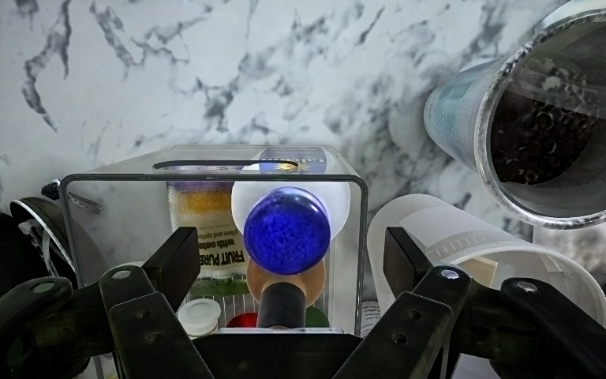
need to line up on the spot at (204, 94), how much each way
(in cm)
Left 7.5 centimetres, then up 6.3 centimetres
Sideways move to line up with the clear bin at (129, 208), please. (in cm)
Left 10.8 centimetres
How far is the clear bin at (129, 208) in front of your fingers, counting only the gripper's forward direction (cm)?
6.3 centimetres
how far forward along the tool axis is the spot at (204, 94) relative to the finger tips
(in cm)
14.1 centimetres
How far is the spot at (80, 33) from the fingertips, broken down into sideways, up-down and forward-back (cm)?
Left 16.9 centimetres, then up 10.9 centimetres, then forward 14.2 centimetres
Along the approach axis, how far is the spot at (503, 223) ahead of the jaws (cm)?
13.8 centimetres
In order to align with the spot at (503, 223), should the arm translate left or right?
Right
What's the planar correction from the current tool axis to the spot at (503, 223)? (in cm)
Right 18.6 centimetres, then down 4.8 centimetres
